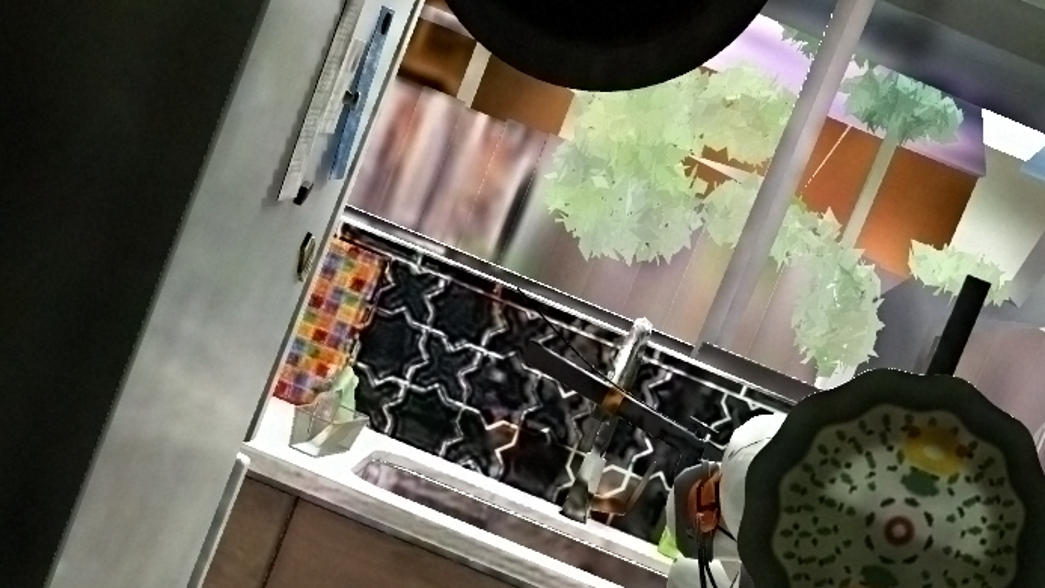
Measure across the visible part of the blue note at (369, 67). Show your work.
Actual size ≈ 17.0 cm
Edge pixels: (335, 179), (388, 7)
Size in pixels = √((388 − 335)² + (179 − 7)²) = 180 px
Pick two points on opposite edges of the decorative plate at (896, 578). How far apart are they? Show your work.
Actual size ≈ 21.8 cm
Edge pixels: (752, 581), (1041, 467)
Size in pixels = √((1041 − 752)² + (581 − 467)²) = 311 px
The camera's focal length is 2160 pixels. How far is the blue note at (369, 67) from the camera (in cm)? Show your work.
Depth = focal length × actual size ÷ size in pixels = 2160 × 17.0 ÷ 180 = 204.0 cm
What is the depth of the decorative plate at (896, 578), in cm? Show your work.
Depth = focal length × actual size ÷ size in pixels = 2160 × 21.8 ÷ 311 = 151.4 cm
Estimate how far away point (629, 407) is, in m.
2.935
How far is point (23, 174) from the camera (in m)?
1.588
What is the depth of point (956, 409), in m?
1.507
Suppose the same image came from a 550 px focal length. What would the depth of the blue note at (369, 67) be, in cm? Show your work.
Depth = focal length × actual size ÷ size in pixels = 550 × 17.0 ÷ 180 = 51.9 cm
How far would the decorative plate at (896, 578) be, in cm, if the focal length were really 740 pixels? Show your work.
Depth = focal length × actual size ÷ size in pixels = 740 × 21.8 ÷ 311 = 51.9 cm
